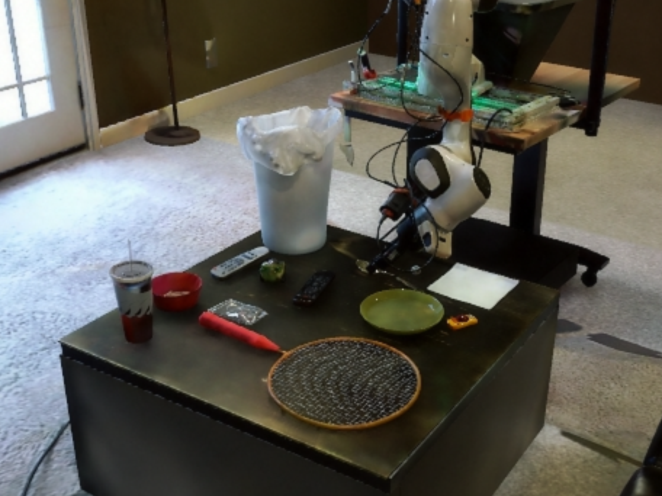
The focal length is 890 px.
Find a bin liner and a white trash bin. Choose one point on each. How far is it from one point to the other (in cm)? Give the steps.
Bin liner: at (272, 141), depth: about 206.3 cm
White trash bin: at (296, 234), depth: about 220.7 cm
Offset across the image: about 21.5 cm
Depth offset = 220.7 - 206.3 = 14.4 cm
Distance = sqrt(offset across the image^2 + depth offset^2) = sqrt(21.5^2 + 14.4^2) = 25.9 cm
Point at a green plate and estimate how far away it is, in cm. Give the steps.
Location: (389, 316)
Edge pixels: (360, 311), (444, 311)
Size in the image = 444 - 360 = 84 px
Real size: about 18.5 cm
Depth = focal length * real size / size in the image = 890 * 18.5 / 84 = 196.0 cm
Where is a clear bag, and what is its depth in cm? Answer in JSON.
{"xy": [241, 313], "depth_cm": 192.7}
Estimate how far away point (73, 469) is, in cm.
206.8
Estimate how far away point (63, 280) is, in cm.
286.4
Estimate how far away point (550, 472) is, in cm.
214.3
